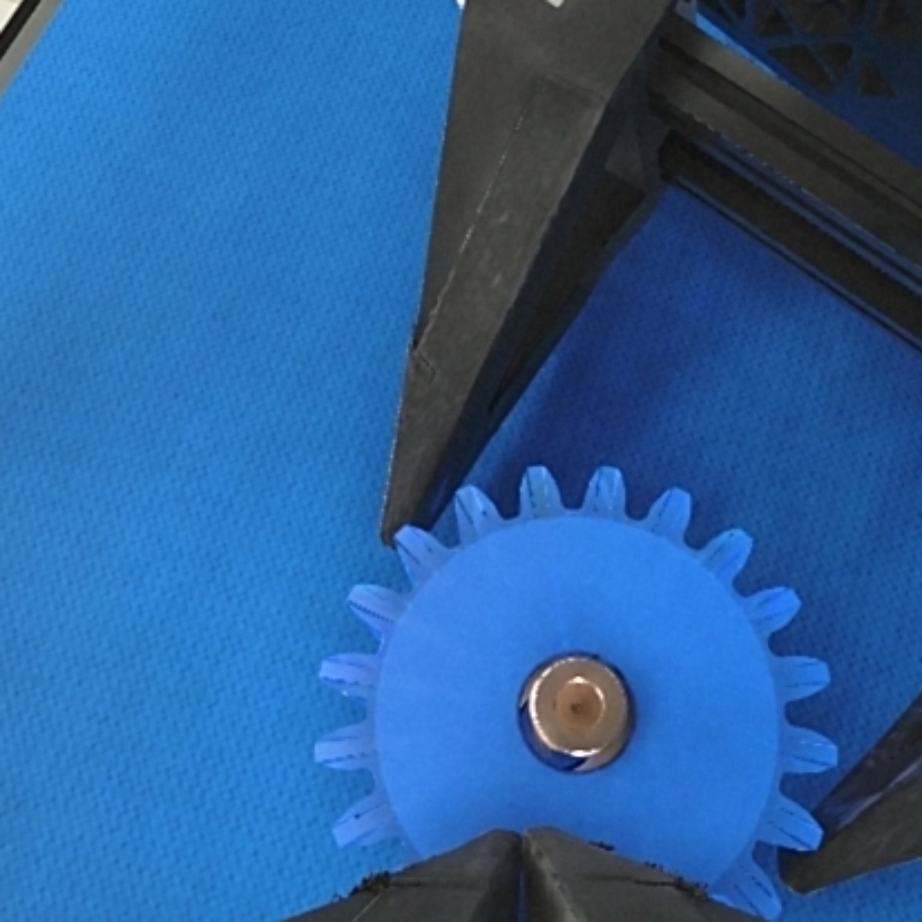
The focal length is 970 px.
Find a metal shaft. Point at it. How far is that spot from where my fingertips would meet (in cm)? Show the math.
Where the fingertips would meet: at (522, 854), depth ≈ 11.1 cm
Metal shaft: at (579, 704), depth ≈ 12.2 cm
Ahead = object depth − fingertip depth = 12.2 − 11.1 = 1.1 cm
Right of the fingertips ≈ 0.7 cm
Down from the fingertips ≈ -1.4 cm
Distance = √(ahead² + right² + down²) = √(1.1² + 0.7² + (-1.4)²) = 1.9 cm
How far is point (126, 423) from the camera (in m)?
0.183
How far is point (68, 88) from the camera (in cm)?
20.8
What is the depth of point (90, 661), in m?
0.168
